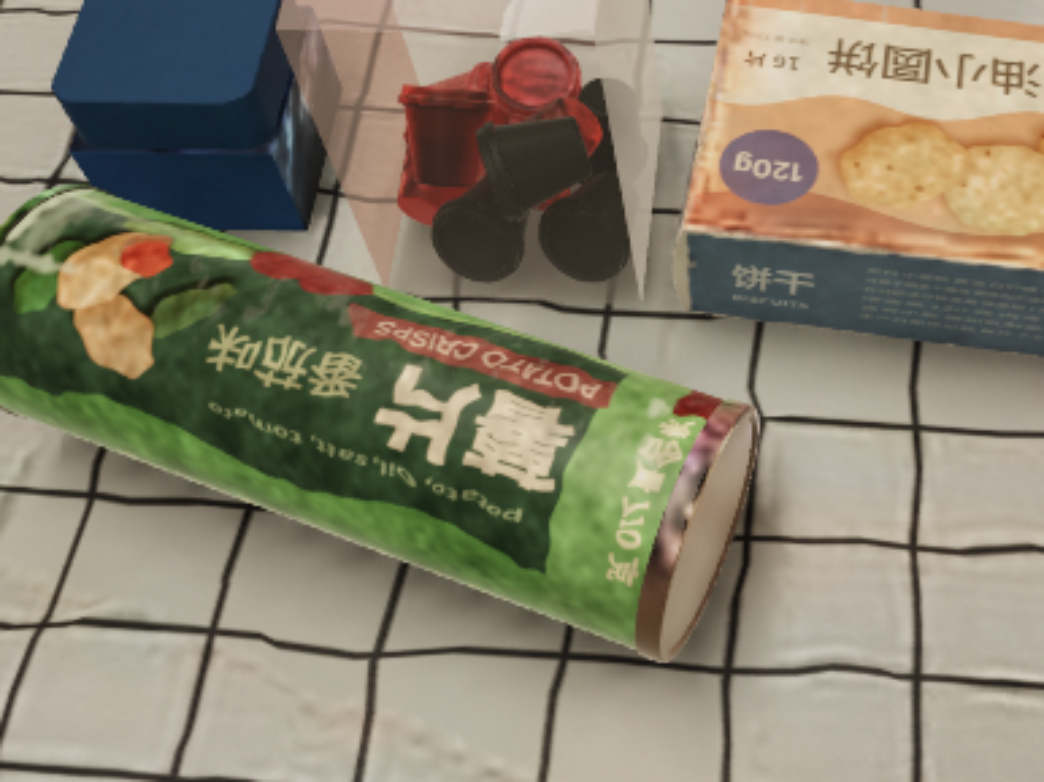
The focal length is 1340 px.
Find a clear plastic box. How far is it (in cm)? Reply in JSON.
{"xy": [453, 104], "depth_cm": 33.6}
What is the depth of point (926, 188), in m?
0.370
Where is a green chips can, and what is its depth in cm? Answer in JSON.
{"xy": [599, 458], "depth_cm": 30.5}
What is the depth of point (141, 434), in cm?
33.6
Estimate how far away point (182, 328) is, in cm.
32.7
